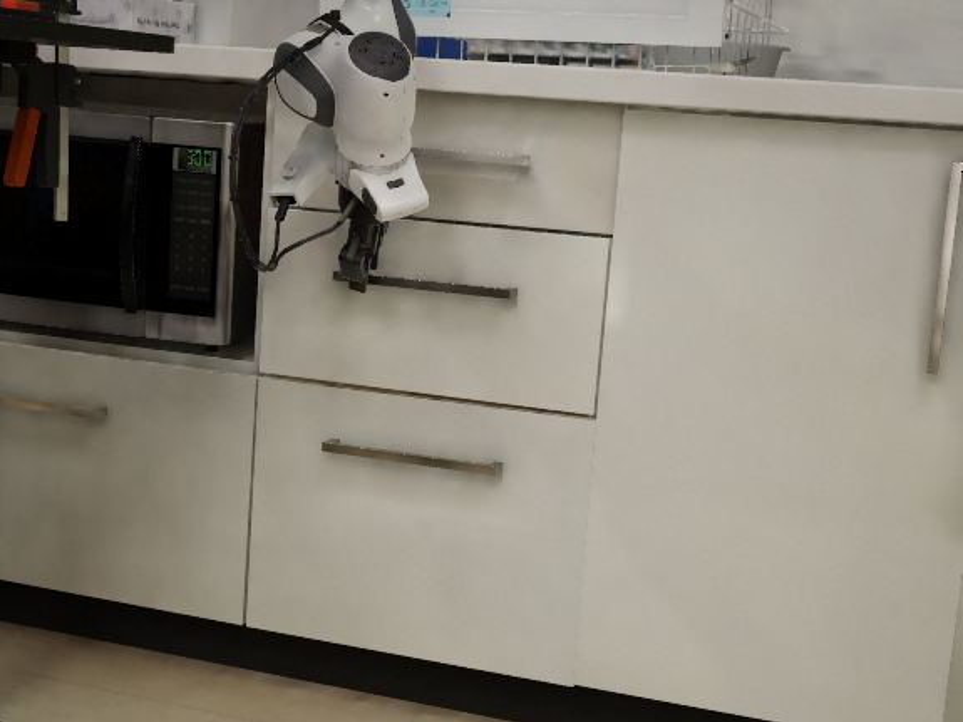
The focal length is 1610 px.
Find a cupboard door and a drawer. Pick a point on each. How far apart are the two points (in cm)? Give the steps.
Cupboard door: at (811, 469), depth ≈ 189.5 cm
Drawer: at (126, 456), depth ≈ 220.8 cm
Gap across the image ≈ 86.7 cm
Depth gap = 220.8 - 189.5 = 31.3 cm
Distance = √(gap across the image² + depth gap²) = √(86.7² + 31.3²) = 92.2 cm
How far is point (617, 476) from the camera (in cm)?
197.6
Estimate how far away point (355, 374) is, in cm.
207.7
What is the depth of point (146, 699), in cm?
214.3
